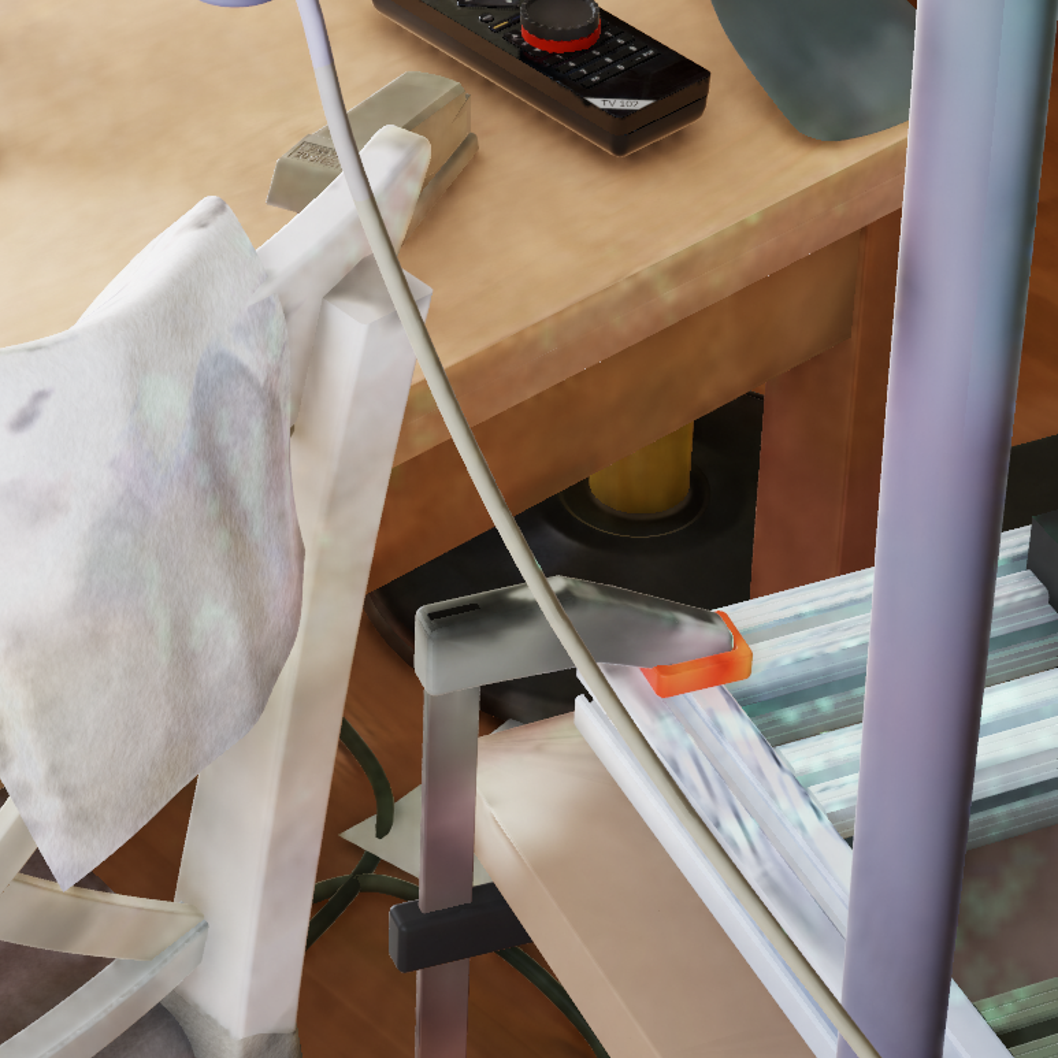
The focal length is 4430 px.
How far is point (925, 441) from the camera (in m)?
1.031
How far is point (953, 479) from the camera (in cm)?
103.6
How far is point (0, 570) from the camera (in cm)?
139.2
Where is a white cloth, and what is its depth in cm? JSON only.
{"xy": [60, 661], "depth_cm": 141.1}
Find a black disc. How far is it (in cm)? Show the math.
Location: (546, 13)
Endpoints: (520, 14), (599, 14)
Span in the image = 599 - 520 = 79 px
Physical span ≈ 3.3 cm
Depth = focal length · physical span / span in the image = 4430 · 3.3 / 79 = 185.1 cm
